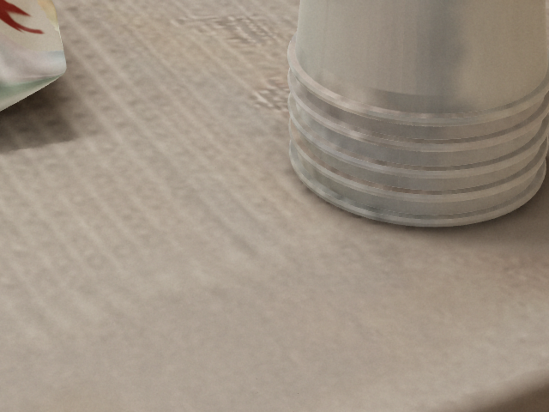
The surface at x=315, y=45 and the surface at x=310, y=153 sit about three centimetres from each other.
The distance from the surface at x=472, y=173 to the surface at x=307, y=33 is six centimetres.
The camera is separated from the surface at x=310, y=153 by forty centimetres.
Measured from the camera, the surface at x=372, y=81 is thirty-seven centimetres away.
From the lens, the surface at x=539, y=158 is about forty centimetres away.
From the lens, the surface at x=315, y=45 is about thirty-eight centimetres away.
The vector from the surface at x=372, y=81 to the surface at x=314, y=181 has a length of four centimetres.
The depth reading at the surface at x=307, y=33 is thirty-eight centimetres.
